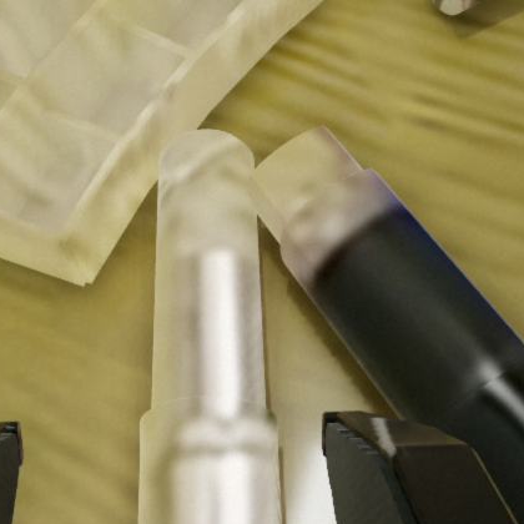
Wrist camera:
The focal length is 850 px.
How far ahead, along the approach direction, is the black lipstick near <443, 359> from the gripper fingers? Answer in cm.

Looks like 1.4cm.

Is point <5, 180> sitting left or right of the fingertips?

My answer: left.

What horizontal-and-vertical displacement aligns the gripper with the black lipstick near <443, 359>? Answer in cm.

3.7cm right and 0.4cm up in the gripper frame.

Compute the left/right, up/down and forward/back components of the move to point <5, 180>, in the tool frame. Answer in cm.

It's 3.2cm left, 1.9cm up and 5.9cm forward in the gripper's frame.

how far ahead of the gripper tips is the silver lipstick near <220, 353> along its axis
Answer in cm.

The silver lipstick near <220, 353> is 2.2cm ahead.

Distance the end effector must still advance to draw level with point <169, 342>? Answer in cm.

2.6cm ahead.

